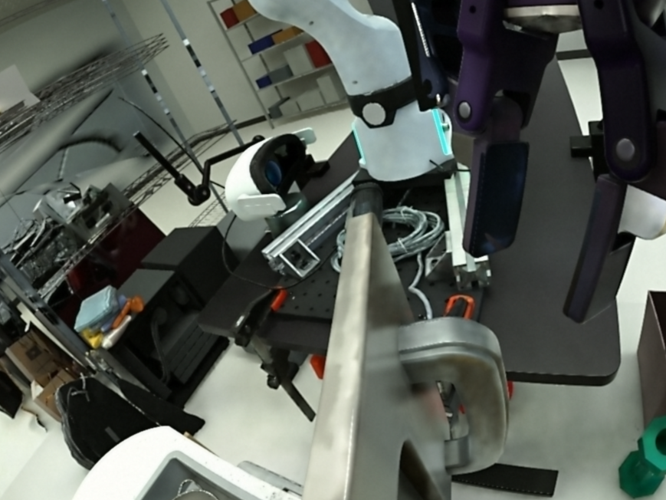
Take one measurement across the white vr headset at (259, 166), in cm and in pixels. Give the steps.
Actual size ~ 10.9 cm
Opposite edges: (239, 157), (293, 181)
Apparent size = sqrt((293 - 239)**2 + (181 - 157)**2) = 59 px
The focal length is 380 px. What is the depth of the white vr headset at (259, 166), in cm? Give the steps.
Distance = focal length * actual size / apparent size = 380 * 10.9 / 59 = 70.2 cm
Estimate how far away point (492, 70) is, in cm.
8.6
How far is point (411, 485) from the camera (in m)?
0.124
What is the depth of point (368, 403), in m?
0.073
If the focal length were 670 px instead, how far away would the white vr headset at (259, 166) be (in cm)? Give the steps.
Distance = focal length * actual size / apparent size = 670 * 10.9 / 59 = 123.8 cm
